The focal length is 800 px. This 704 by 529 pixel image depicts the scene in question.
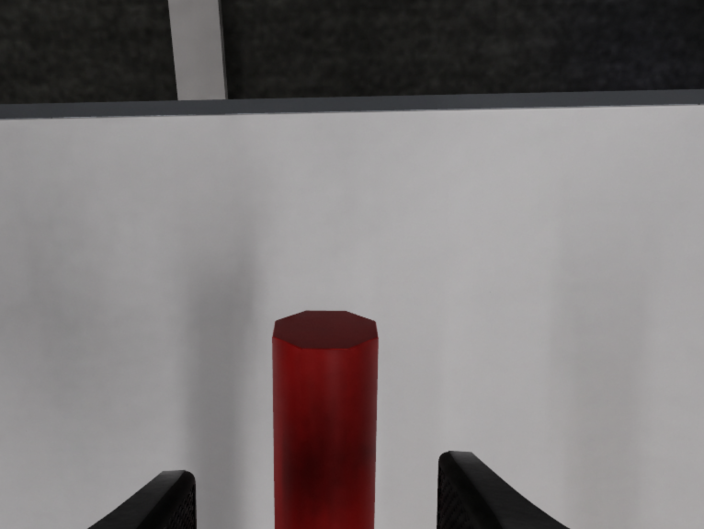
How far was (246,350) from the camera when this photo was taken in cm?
27.8

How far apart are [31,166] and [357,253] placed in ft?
0.350

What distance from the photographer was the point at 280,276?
0.265 meters

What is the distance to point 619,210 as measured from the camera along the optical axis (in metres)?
0.257

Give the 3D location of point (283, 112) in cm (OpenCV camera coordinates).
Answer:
(-2.1, -4.6, 24.1)

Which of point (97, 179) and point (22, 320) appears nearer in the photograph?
point (97, 179)

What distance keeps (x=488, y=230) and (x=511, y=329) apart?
1.52 inches

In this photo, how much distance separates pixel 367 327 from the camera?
17.1 cm

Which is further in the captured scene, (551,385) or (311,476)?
(551,385)

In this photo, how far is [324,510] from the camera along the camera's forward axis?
0.559ft

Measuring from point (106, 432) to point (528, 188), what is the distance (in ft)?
0.568

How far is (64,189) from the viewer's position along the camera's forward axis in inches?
9.82

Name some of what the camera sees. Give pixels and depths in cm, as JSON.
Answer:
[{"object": "red-ended wooden bar", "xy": [323, 370], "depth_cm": 16.1}]

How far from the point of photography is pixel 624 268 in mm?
267

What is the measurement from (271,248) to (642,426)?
0.491 feet

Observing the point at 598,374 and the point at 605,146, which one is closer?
the point at 605,146

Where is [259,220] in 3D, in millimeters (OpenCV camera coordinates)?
(-30, -14, 256)

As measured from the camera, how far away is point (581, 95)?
254 millimetres
